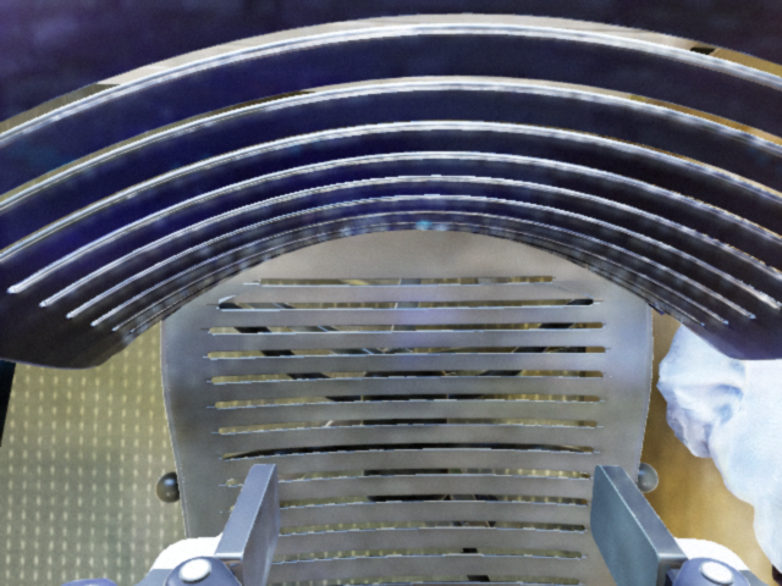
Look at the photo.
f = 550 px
The forward distance from the fingertips along the gripper's pointing direction to the black office chair at <490, 195> is 0.15 meters.
In the gripper's frame, the black office chair at <490, 195> sits relative to its pointing line, up or down, at 0.07 meters up.
In the gripper frame, the vertical correction needed to align with point <640, 216> is 0.06 meters up.
Aligning the claw with point <170, 164> in the end effector's frame takes 0.10 meters left and 0.09 meters up.
Distance from the claw tips to point <524, 92> is estimated at 0.14 meters.
